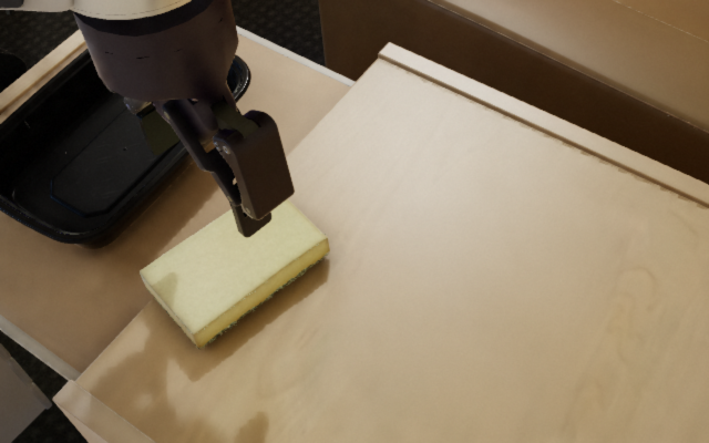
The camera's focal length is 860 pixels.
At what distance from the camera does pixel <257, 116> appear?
16.9 in

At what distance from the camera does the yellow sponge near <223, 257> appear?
23.1 in

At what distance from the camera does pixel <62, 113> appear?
28.8 in

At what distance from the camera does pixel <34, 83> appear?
30.6 in

